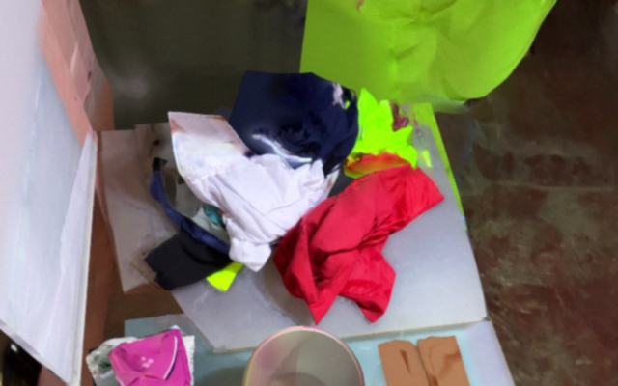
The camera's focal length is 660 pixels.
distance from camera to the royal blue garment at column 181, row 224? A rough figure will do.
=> ~205 cm
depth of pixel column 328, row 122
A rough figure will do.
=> ~205 cm
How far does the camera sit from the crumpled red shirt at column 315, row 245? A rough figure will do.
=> ~189 cm
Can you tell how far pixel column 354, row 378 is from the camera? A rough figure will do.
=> ~170 cm
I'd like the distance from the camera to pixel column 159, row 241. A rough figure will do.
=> ~206 cm
